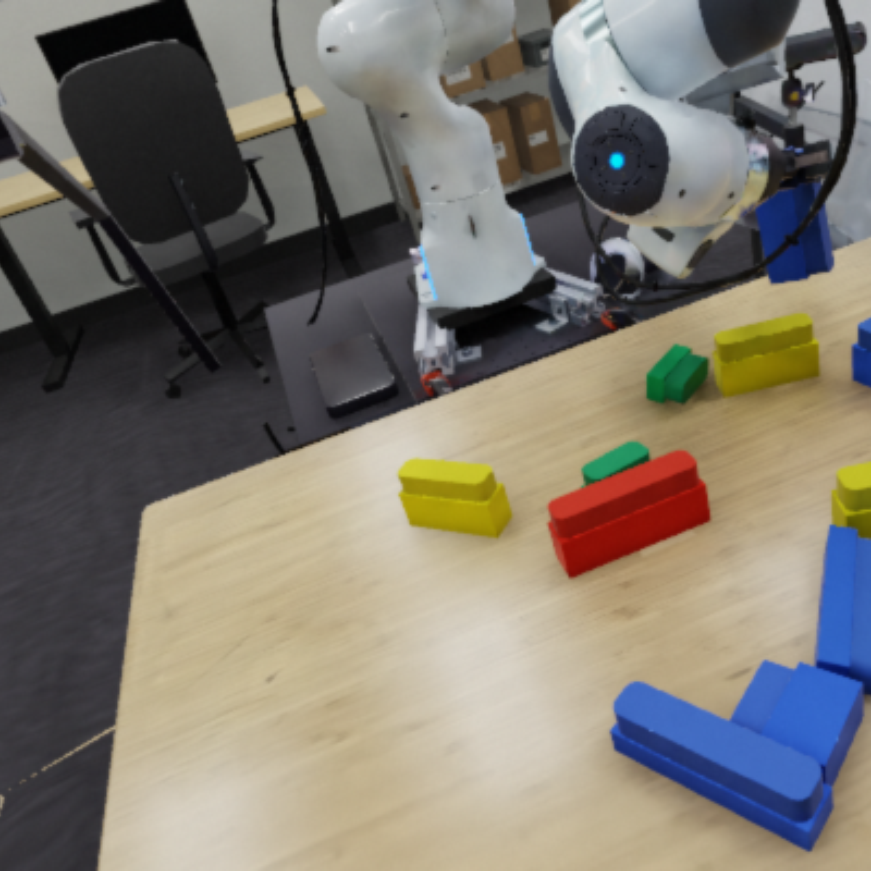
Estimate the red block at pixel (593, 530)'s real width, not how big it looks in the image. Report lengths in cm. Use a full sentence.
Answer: A gripper closing on the red block at pixel (593, 530) needs an opening of about 7 cm.
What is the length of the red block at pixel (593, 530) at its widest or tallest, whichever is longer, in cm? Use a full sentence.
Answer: Judging from the image, the red block at pixel (593, 530) is about 13 cm long.
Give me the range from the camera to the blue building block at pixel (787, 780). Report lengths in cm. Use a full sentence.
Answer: From the viewpoint of this photo, the blue building block at pixel (787, 780) is 45 cm away.
